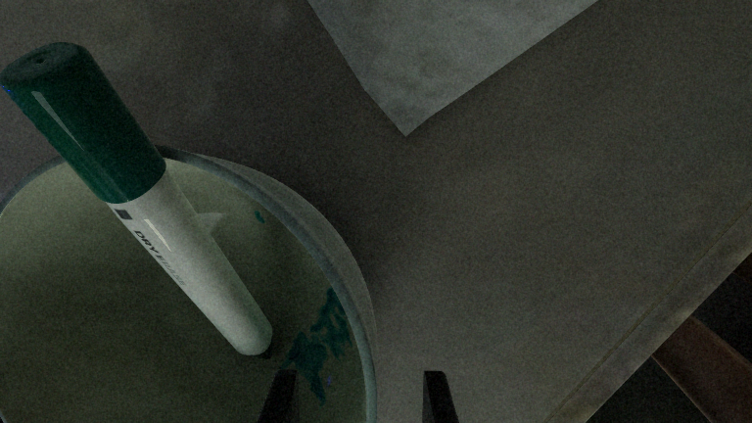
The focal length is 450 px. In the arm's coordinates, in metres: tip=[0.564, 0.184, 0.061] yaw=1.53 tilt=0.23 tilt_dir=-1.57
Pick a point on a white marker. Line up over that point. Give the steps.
White marker: at (221, 291)
Spot straight below the gripper: (368, 376)
Error right in the image ≈ -0.051 m
Error up in the image ≈ 0.030 m
Image right, in the arm's axes = (cos(yaw), sin(yaw)) = (cos(1.53), sin(1.53)) = (0.041, 0.999)
Image up, in the arm's axes = (-sin(yaw), cos(yaw)) = (-0.999, 0.041)
Move = error right × image right + error up × image up = -0.051 × (0.041, 0.999) + 0.030 × (-0.999, 0.041) = (-0.032, -0.050) m
Target = tip + move = (0.564, 0.184) + (-0.032, -0.050) = (0.532, 0.134) m
Distance to move = √((-0.032)² + (-0.050)²) = 0.059 m
Lined up before moving (within 0.02 m)? 0.059 ≥ 0.02, so no
